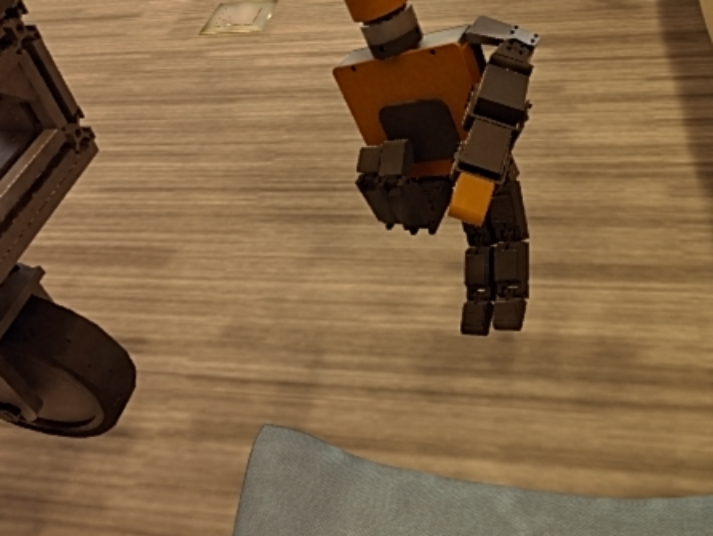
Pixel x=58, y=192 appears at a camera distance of 49 cm.
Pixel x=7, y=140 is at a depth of 49 cm.
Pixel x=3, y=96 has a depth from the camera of 46 cm.
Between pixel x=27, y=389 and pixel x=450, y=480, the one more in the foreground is pixel x=450, y=480.
